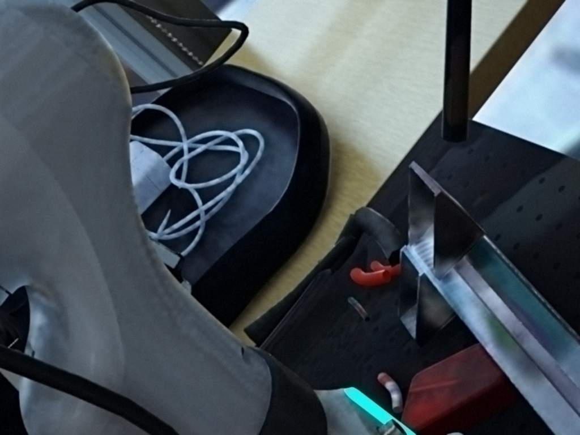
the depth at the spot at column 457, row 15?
3.6 feet.
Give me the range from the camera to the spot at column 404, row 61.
4.8 feet.
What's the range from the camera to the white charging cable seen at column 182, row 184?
4.8 feet.
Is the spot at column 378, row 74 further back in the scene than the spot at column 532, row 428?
Yes.
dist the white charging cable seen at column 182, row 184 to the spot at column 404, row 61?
0.7 feet.
